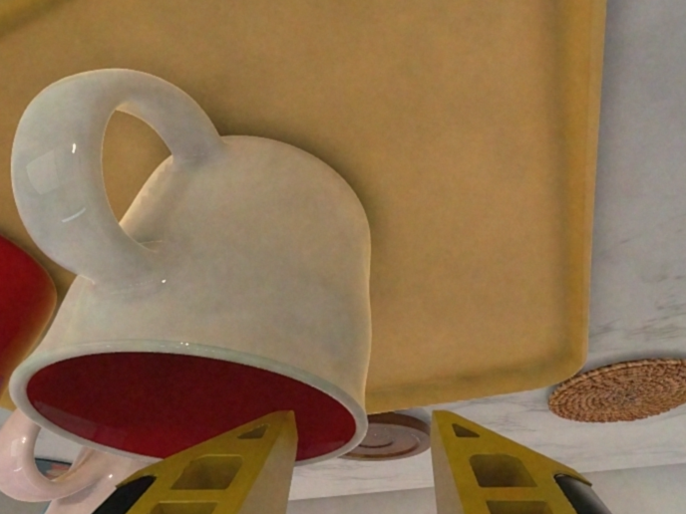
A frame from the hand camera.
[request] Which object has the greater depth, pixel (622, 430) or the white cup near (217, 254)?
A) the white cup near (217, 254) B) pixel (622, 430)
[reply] B
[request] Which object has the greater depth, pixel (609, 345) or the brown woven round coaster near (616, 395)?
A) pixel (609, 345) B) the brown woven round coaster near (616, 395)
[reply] B
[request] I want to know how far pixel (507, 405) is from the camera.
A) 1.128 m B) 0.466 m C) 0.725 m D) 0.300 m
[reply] D
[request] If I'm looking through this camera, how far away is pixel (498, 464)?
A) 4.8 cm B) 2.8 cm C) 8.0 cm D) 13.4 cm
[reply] C
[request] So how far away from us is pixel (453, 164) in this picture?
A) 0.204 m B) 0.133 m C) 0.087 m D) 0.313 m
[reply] B
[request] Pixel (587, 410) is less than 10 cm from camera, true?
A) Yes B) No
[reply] B
